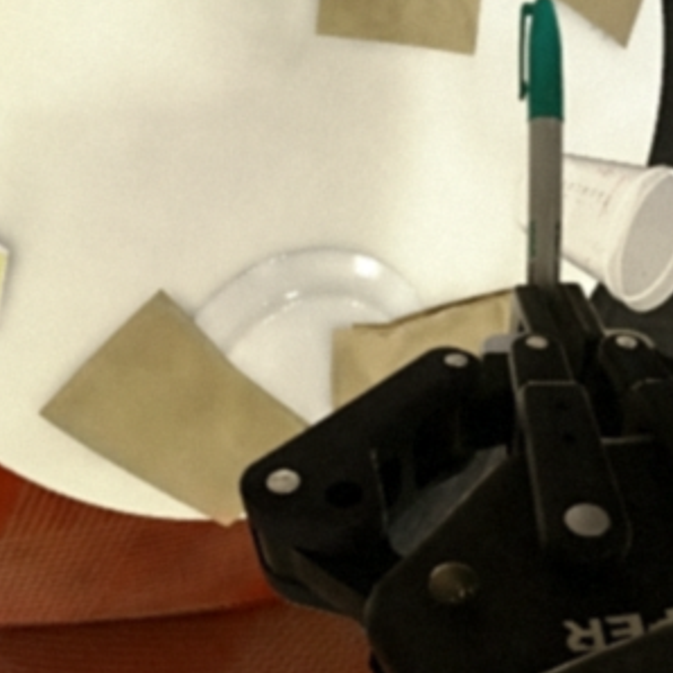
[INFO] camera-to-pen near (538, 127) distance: 6.2 inches
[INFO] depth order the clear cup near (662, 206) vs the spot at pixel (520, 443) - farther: the clear cup near (662, 206)
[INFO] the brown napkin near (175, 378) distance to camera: 12.5 inches
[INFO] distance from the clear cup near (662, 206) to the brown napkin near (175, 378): 13.3 inches
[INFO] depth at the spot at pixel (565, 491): 2.8 inches
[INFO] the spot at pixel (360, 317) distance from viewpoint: 13.6 inches
